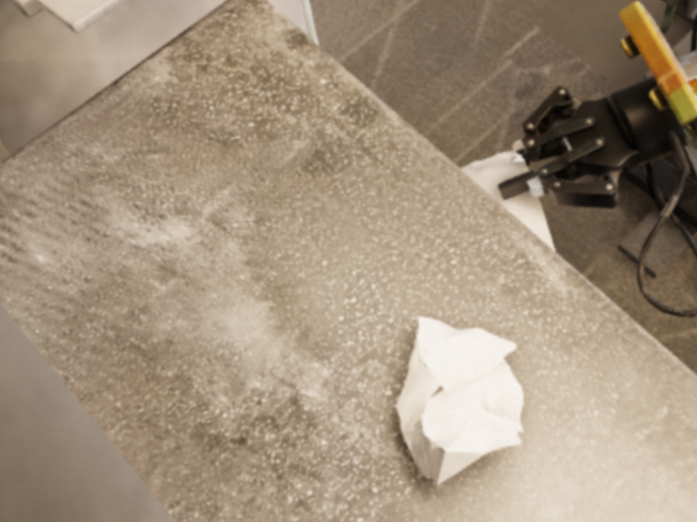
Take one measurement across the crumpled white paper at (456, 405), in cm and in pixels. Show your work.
Physical size ~ 8.6 cm
Opposite edges: (401, 394), (518, 419)
Size in pixels = sqrt((518 - 401)**2 + (419 - 394)**2) = 120 px
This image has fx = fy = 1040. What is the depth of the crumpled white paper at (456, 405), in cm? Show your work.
Distance = focal length * physical size / size in pixels = 1040 * 8.6 / 120 = 74.5 cm
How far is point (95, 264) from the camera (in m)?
0.831
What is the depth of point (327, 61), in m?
0.929
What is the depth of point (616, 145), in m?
0.955
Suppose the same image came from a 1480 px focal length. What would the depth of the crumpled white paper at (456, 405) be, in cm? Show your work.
Distance = focal length * physical size / size in pixels = 1480 * 8.6 / 120 = 106.1 cm
